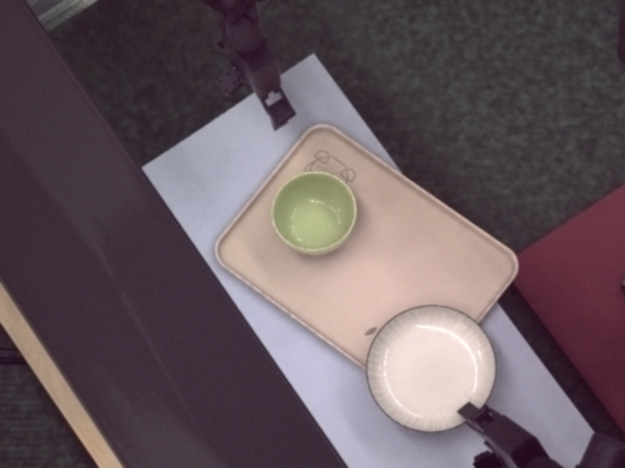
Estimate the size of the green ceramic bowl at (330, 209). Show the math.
Physical size ≈ 12.1 cm
Opposite edges: (285, 241), (344, 182)
Apparent size = √((344 − 285)² + (241 − 182)²) = 83 px
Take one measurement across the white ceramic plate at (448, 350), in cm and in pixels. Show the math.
Physical size ≈ 18.4 cm
Opposite edges: (383, 412), (478, 323)
Apparent size = √((478 − 383)² + (412 − 323)²) = 130 px
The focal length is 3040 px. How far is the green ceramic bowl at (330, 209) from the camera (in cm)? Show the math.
Depth = focal length × physical size ÷ apparent size = 3040 × 12.1 ÷ 83 = 443.2 cm
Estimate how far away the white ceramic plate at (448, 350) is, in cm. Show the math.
Depth = focal length × physical size ÷ apparent size = 3040 × 18.4 ÷ 130 = 430.3 cm
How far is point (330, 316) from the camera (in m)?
4.349
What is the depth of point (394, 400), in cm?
426.0
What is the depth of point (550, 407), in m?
4.295
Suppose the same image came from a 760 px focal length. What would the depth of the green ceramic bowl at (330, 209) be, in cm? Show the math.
Depth = focal length × physical size ÷ apparent size = 760 × 12.1 ÷ 83 = 110.8 cm
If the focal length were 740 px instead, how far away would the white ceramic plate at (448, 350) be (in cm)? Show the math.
Depth = focal length × physical size ÷ apparent size = 740 × 18.4 ÷ 130 = 104.7 cm
